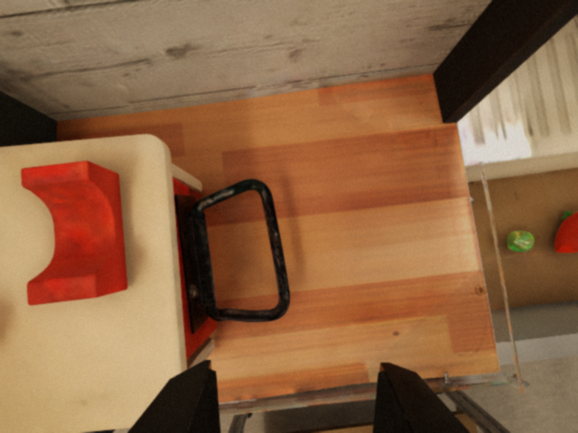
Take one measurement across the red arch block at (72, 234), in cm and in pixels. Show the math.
True size ≈ 6.0 cm
Opposite edges: (67, 163), (78, 299)
Size in pixels = √((78 - 67)² + (299 - 163)²) = 136 px
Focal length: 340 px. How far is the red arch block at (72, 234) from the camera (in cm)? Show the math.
Distance from the camera = focal length · true size / size in pixels = 340 · 6.0 / 136 = 15.0 cm
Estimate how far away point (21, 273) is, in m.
0.176
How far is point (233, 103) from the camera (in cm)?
29.1
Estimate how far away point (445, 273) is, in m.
0.277
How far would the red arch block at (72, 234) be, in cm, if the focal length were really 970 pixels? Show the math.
Distance from the camera = focal length · true size / size in pixels = 970 · 6.0 / 136 = 42.8 cm
